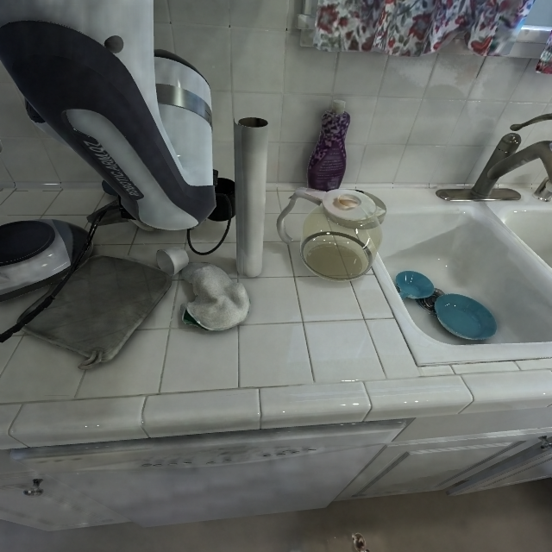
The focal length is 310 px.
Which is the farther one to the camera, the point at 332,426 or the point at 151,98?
the point at 332,426

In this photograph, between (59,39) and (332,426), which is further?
(332,426)

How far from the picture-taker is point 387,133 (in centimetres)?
78.7

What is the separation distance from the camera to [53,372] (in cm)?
44.4

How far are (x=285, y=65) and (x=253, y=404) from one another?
0.678m

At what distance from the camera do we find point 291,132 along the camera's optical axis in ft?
2.498

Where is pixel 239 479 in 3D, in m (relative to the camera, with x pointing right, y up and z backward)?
(-0.075, -0.417, -0.629)

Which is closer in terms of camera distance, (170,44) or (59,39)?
(59,39)

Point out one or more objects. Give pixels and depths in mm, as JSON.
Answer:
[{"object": "cabinet door", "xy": [503, 475], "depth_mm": 865}, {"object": "white tube", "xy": [254, 217], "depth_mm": 505}, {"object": "faucet", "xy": [504, 159], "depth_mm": 765}, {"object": "carafe lid", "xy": [353, 199], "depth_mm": 556}, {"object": "dishwasher door", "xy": [235, 459], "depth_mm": 510}, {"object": "grey cloth", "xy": [77, 311], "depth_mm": 503}]

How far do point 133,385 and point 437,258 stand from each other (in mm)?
879

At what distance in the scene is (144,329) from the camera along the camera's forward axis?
0.505m

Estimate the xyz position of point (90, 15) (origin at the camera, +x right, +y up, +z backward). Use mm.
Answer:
(-84, 118, -138)

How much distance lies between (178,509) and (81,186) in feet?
2.863

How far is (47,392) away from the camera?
42.3cm

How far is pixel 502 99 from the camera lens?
75.6cm

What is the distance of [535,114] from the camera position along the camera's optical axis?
0.789 meters

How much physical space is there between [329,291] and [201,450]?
1.130ft

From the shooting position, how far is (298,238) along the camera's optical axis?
0.699m
